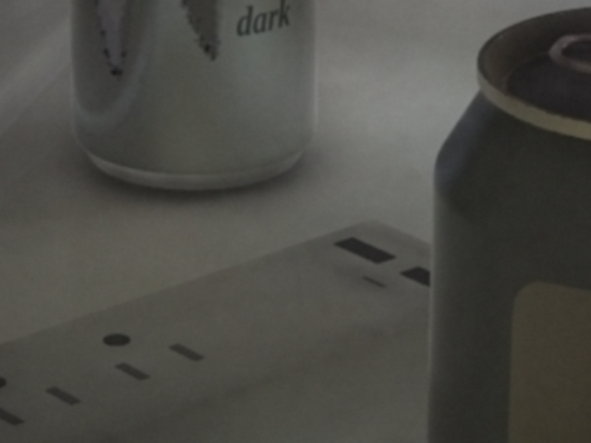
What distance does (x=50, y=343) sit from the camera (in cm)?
61.7

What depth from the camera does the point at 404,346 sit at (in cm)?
62.7

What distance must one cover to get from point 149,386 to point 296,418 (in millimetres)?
30

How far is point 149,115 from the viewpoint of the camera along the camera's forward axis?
29.74 inches

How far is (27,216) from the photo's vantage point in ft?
2.463

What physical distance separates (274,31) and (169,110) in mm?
29

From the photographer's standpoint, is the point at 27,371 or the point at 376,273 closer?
the point at 27,371

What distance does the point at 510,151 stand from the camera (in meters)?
0.475

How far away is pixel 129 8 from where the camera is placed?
748mm

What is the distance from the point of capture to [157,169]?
760 millimetres

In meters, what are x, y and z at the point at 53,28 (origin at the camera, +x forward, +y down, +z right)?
(0.867, -0.050, -0.062)

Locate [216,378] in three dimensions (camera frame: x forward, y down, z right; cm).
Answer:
(60.3, 2.8, -1.4)

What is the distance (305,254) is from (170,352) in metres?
0.052

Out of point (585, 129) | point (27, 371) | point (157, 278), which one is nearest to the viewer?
point (585, 129)

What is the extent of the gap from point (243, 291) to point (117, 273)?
3.41 inches

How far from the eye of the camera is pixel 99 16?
29.68 inches

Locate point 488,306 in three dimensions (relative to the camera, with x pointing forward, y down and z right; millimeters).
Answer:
(479, 12, 28)

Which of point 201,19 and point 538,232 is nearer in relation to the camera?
point 538,232

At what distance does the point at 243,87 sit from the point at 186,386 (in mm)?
165

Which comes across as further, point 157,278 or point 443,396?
point 157,278

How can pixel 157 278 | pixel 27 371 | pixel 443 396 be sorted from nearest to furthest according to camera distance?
pixel 443 396 → pixel 27 371 → pixel 157 278

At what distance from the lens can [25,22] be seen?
0.871 metres

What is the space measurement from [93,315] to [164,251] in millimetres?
105
